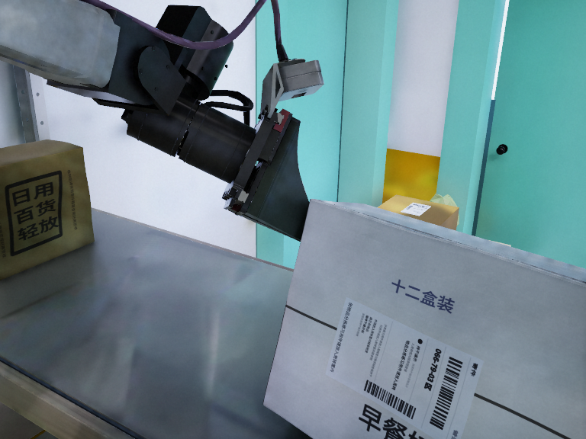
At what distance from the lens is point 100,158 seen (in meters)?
1.32

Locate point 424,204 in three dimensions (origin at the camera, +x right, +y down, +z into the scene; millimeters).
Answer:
(523, -59, 2265)

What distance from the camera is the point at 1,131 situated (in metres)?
1.10

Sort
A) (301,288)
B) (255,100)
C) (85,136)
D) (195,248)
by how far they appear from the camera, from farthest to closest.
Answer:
1. (255,100)
2. (85,136)
3. (195,248)
4. (301,288)

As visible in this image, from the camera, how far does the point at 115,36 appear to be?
16.25 inches

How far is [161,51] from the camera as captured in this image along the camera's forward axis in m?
0.45

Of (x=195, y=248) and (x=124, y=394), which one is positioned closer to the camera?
(x=124, y=394)

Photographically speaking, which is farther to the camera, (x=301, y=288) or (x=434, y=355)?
(x=301, y=288)

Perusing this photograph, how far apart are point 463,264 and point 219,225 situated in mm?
1384

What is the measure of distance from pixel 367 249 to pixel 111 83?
9.45 inches

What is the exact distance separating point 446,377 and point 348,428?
0.10 metres

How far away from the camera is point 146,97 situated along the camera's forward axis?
0.45m

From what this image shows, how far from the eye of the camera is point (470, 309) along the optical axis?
1.382ft

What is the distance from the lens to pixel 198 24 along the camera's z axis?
51.4 cm

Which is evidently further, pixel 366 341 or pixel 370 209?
pixel 370 209

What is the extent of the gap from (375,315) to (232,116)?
51.74 inches

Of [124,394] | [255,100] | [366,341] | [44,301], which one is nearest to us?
[366,341]

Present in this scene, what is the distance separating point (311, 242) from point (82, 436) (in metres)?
0.31

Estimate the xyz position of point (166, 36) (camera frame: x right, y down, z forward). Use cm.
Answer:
(-10.0, -14.5, 45.0)

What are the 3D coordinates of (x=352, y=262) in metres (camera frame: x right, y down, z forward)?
(0.051, 0.037, 0.488)

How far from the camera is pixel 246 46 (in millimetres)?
1690

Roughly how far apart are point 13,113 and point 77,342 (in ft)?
2.06

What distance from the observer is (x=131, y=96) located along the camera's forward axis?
0.44 metres
